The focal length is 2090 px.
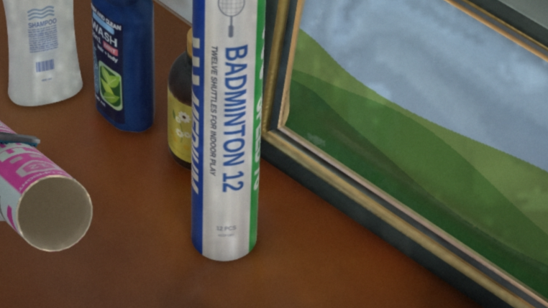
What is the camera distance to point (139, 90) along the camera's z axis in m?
2.248

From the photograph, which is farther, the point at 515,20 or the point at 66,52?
the point at 66,52

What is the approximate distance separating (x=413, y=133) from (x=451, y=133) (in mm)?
53

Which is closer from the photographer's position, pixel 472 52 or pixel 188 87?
pixel 472 52

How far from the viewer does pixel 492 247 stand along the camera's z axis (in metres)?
2.111

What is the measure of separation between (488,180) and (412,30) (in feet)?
0.546

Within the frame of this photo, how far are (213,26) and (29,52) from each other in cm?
38.9

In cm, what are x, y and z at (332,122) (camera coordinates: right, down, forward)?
(6.1, -3.3, 218.6)

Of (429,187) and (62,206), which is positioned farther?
(429,187)

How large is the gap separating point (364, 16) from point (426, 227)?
231 mm

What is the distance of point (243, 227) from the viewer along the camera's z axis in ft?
7.024

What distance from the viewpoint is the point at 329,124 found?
219.6cm

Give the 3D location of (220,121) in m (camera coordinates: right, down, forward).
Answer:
(-0.052, -0.031, 2.022)

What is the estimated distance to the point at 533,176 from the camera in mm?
2015

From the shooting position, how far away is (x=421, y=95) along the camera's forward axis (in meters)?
2.080

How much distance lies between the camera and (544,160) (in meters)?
1.997

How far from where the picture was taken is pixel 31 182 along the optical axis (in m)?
1.813

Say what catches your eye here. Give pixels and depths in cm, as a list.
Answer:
- white bottle (34, 62): 227.4 cm
- blue pump bottle (133, 51): 220.3 cm
